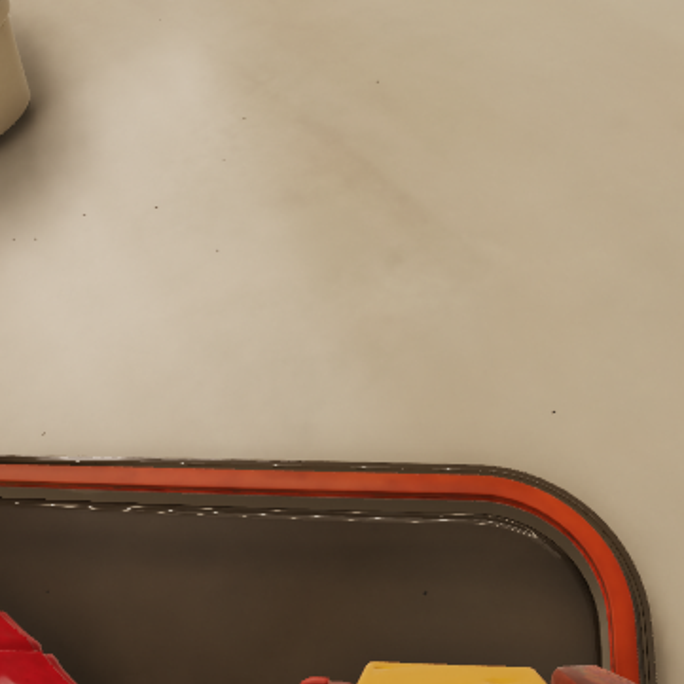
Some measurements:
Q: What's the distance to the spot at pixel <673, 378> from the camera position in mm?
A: 193 mm.
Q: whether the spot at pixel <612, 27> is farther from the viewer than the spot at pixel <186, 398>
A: Yes.
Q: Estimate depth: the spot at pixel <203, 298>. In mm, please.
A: 229 mm.
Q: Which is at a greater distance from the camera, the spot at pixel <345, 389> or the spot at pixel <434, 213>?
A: The spot at pixel <434, 213>.
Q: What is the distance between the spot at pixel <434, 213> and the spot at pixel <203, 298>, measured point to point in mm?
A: 81 mm.
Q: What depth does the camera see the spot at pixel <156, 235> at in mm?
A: 250 mm.
